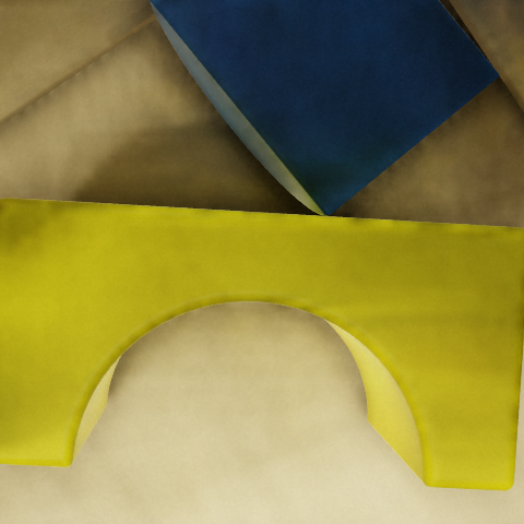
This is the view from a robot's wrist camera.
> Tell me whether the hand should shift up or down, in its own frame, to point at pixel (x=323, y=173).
up
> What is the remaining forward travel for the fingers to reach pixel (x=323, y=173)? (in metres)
0.014 metres
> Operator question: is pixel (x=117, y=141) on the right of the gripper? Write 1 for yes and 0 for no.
0
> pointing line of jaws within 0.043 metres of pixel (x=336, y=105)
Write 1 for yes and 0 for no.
1
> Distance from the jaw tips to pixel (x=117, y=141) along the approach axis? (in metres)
0.033 metres
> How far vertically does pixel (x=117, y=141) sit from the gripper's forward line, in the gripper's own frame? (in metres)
0.017 metres up
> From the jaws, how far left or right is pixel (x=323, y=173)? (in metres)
0.004 metres to the right
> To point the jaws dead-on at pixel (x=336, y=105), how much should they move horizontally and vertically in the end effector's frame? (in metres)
0.006 metres to the right / 0.026 metres up
